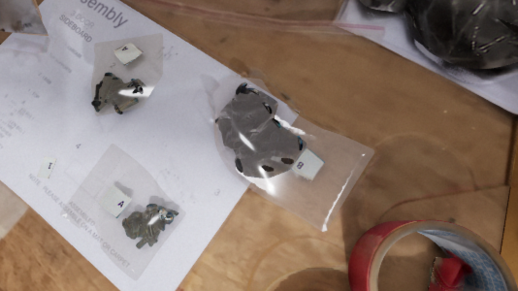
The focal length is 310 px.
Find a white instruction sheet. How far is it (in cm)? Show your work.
Position in the image: (38, 119)
Opposite edges: (41, 216), (192, 45)
Span in pixels = sqrt((192 - 41)^2 + (216 - 45)^2) = 228 px
True span ≈ 21.3 cm
Distance = focal length * true span / span in pixels = 310 * 21.3 / 228 = 29.0 cm
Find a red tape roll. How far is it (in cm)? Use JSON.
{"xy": [475, 278], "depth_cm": 21.4}
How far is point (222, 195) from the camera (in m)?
0.268
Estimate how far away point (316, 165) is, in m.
0.259
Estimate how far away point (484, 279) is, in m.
0.205
